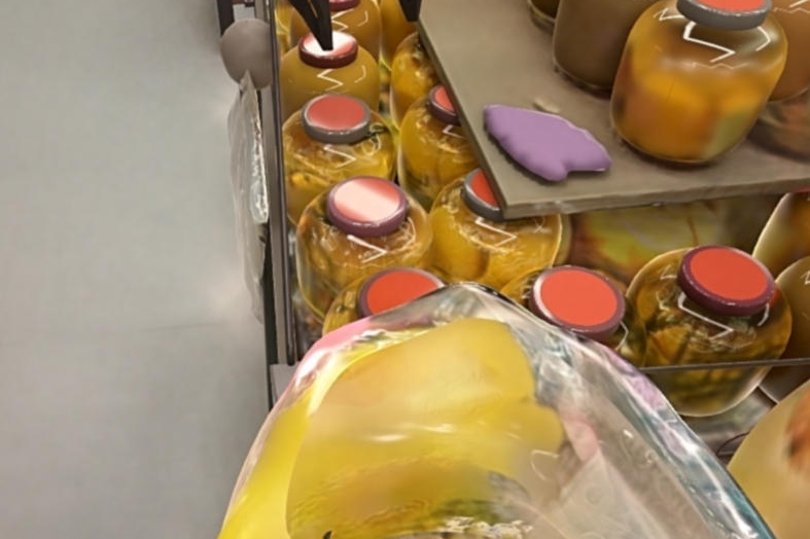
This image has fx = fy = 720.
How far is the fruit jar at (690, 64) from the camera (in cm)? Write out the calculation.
Real size: about 12.5 cm
Endpoints: (630, 34), (766, 102)
Size in pixels = sqrt((766 - 630)^2 + (102 - 34)^2) = 152 px
Depth = focal length * real size / size in pixels = 720 * 12.5 / 152 = 59.2 cm
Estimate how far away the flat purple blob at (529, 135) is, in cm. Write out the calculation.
Real size: about 12.5 cm
Endpoints: (483, 111), (596, 170)
Size in pixels = sqrt((596 - 483)^2 + (170 - 111)^2) = 127 px
Depth = focal length * real size / size in pixels = 720 * 12.5 / 127 = 70.9 cm
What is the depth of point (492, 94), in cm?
73.8
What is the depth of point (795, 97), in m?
0.727
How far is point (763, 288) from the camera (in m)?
0.576
